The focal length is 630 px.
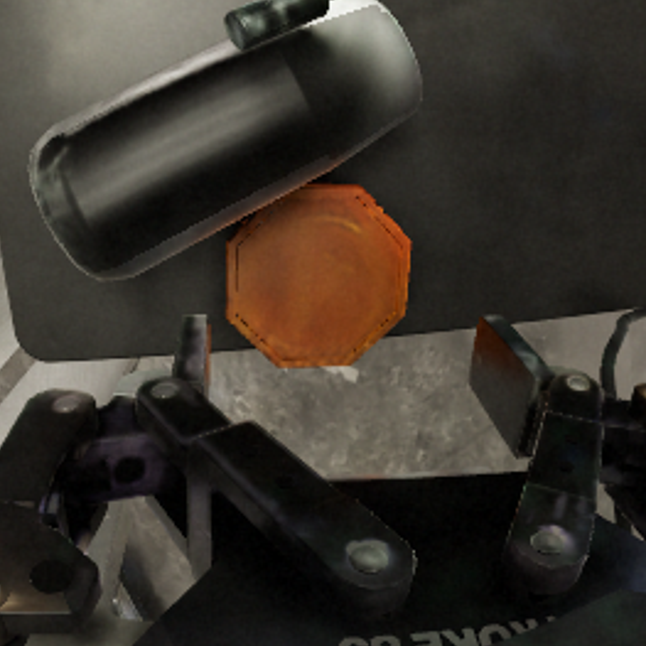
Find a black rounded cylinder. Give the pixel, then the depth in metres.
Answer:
(178, 138), 0.153 metres

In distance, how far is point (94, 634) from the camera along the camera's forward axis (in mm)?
73

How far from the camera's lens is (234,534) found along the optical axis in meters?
0.10

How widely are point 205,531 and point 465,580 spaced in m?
0.04

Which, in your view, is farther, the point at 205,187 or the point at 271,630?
the point at 205,187

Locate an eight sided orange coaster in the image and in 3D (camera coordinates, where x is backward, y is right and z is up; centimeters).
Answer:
(332, 300), at (-21.8, 0.3, 0.8)

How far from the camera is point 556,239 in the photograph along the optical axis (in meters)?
0.23

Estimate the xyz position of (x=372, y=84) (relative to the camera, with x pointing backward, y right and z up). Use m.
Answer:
(-0.160, 0.014, 0.063)

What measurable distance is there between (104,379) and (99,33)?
748mm

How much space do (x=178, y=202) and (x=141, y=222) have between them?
1.1 centimetres

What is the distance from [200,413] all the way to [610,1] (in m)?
0.21

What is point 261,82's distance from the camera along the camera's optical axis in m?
0.15

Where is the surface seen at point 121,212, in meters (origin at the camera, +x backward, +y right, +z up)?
(-0.156, -0.052, 0.028)

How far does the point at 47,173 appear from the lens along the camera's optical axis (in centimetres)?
15.3

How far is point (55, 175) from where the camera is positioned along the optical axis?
0.15 m

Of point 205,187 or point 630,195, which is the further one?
point 630,195

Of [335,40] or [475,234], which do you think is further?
[475,234]

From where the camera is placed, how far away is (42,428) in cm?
10.1

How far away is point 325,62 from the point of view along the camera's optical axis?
0.508ft
